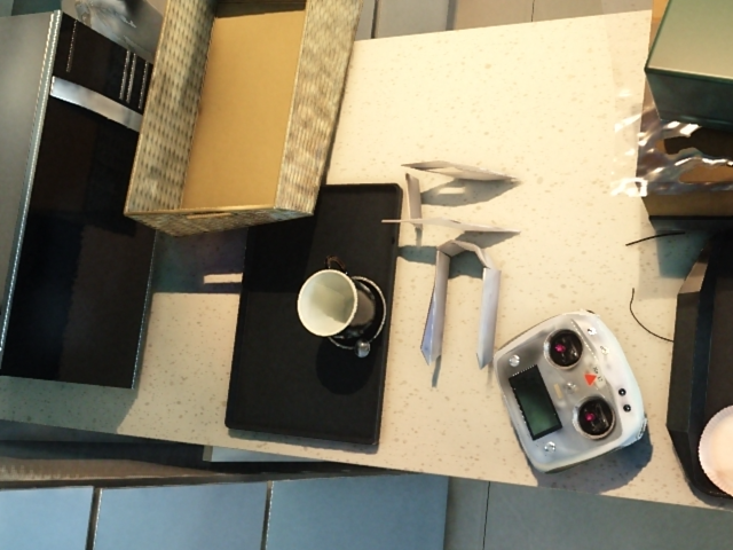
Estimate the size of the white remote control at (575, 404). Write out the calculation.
Real size ≈ 17.4 cm
Opposite edges: (540, 322), (598, 458)
Size in pixels = sqrt((598 - 540)^2 + (458 - 322)^2) = 148 px
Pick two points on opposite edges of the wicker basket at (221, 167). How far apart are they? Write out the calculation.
Real size ≈ 28.2 cm
Opposite edges: (147, 94), (332, 132)
Size in pixels = sqrt((332 - 147)^2 + (132 - 94)^2) = 189 px
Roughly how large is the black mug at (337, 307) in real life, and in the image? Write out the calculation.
Real size ≈ 10.2 cm
Opposite edges: (309, 279), (363, 333)
Size in pixels = sqrt((363 - 309)^2 + (333 - 279)^2) = 76 px
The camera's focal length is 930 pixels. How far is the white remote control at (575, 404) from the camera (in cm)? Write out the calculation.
Depth = focal length * real size / size in pixels = 930 * 17.4 / 148 = 109.3 cm
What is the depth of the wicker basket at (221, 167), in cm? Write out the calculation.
Depth = focal length * real size / size in pixels = 930 * 28.2 / 189 = 138.8 cm
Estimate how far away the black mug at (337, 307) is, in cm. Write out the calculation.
Depth = focal length * real size / size in pixels = 930 * 10.2 / 76 = 124.8 cm
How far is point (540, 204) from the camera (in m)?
1.221
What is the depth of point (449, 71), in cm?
131.5
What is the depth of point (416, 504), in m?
1.898
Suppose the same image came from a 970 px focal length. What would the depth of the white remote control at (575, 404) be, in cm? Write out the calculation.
Depth = focal length * real size / size in pixels = 970 * 17.4 / 148 = 114.0 cm
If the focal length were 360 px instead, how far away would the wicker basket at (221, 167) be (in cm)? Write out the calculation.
Depth = focal length * real size / size in pixels = 360 * 28.2 / 189 = 53.7 cm
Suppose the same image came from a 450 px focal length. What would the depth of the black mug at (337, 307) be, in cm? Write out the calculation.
Depth = focal length * real size / size in pixels = 450 * 10.2 / 76 = 60.4 cm
